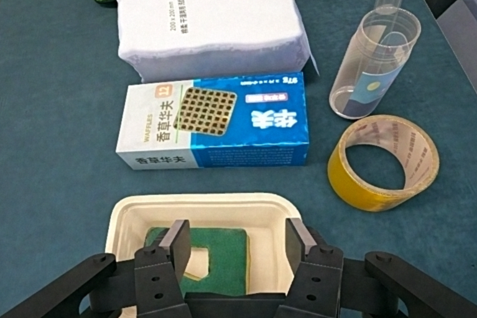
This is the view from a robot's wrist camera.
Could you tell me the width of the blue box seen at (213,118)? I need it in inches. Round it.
around 4 in
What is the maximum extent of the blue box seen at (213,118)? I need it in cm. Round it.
around 21 cm
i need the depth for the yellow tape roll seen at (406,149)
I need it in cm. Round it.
around 30 cm
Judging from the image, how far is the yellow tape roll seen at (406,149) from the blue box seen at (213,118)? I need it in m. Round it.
around 0.21 m
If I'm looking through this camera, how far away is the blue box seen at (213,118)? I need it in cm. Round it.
around 31 cm
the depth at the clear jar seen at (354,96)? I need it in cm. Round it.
around 30 cm
